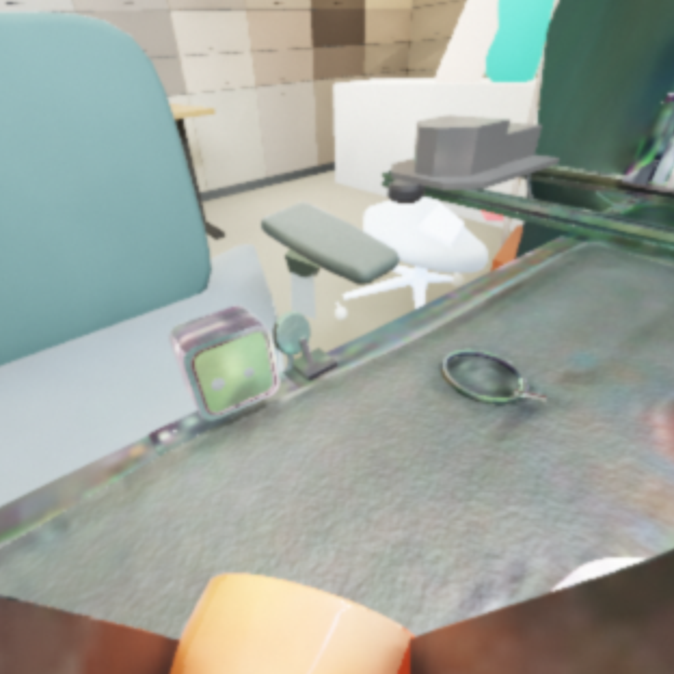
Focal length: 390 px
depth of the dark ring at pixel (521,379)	244 mm
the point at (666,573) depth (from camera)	19 mm
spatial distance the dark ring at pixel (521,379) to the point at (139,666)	241 mm
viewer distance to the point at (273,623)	51 mm
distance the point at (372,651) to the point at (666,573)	48 mm
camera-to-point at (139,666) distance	42 mm
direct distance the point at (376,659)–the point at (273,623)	15 mm
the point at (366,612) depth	53 mm
